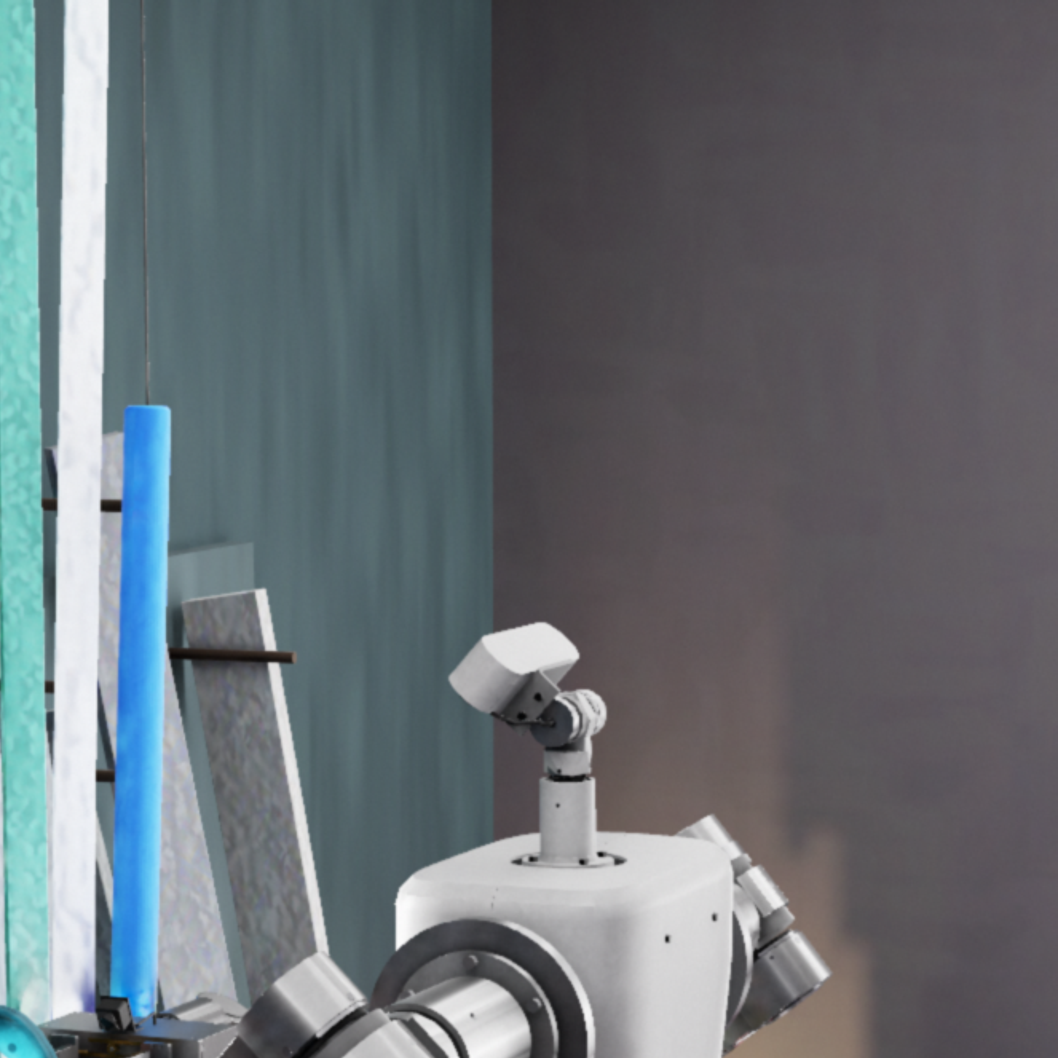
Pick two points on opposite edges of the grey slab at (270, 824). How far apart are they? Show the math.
True size ≈ 10.5 cm
Endpoints: (221, 833), (306, 818)
Size in pixels = √((306 - 221)² + (833 - 818)²) = 86 px
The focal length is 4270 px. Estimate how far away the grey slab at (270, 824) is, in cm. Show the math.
Distance = focal length · true size / size in pixels = 4270 · 10.5 / 86 = 521.3 cm
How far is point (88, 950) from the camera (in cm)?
416.2
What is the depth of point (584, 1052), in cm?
311.6
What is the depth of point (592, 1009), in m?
3.16
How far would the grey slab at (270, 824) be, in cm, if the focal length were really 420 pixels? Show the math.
Distance = focal length · true size / size in pixels = 420 · 10.5 / 86 = 51.3 cm
